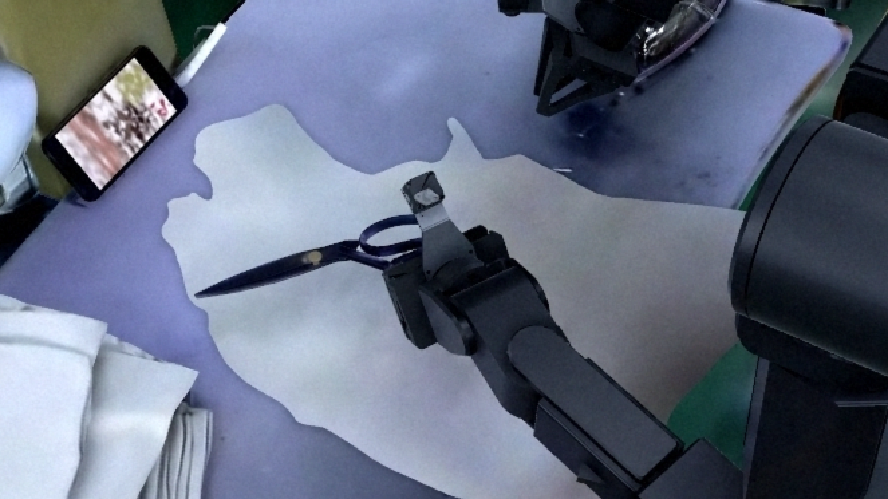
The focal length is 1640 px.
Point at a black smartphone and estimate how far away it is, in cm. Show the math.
Position in the image: (113, 109)
Opposite edges: (87, 94), (143, 151)
Apparent size = √((143 − 87)² + (151 − 94)²) = 80 px
True size ≈ 8.0 cm
Distance = focal length × true size ÷ apparent size = 1640 × 8.0 ÷ 80 = 164.0 cm
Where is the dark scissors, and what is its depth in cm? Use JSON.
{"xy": [331, 253], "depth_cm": 146.5}
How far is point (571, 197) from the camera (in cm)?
159.4
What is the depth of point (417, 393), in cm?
147.7
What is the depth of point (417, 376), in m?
1.49
